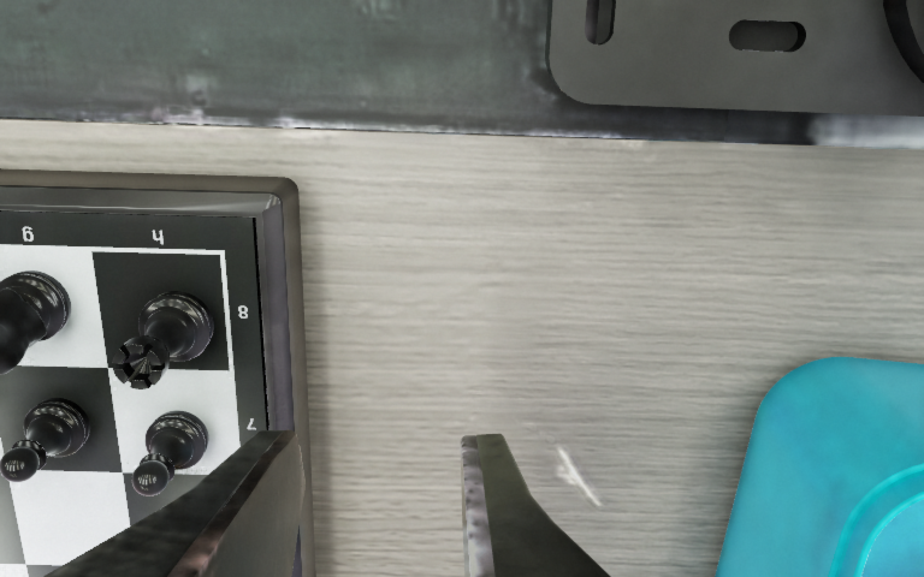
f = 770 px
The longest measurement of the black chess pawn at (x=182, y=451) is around 0.025 metres.
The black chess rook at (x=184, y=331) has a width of 0.015 metres.
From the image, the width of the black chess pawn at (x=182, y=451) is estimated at 0.014 metres.
